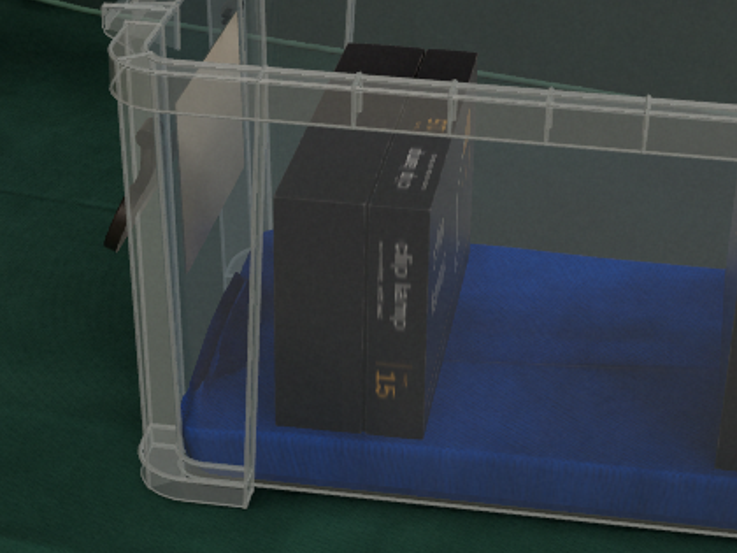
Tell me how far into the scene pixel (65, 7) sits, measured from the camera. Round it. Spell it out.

One hundred eight centimetres

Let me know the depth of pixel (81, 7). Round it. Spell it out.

One hundred eight centimetres

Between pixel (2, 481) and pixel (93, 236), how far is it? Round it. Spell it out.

Nineteen centimetres

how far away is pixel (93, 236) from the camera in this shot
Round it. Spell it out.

Eighty-four centimetres

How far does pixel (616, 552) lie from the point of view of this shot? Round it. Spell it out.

Sixty-four centimetres

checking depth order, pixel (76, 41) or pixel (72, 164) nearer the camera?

Pixel (72, 164)

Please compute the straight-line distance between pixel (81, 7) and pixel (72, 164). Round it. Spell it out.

Twenty centimetres

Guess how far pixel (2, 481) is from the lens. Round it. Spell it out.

Sixty-seven centimetres

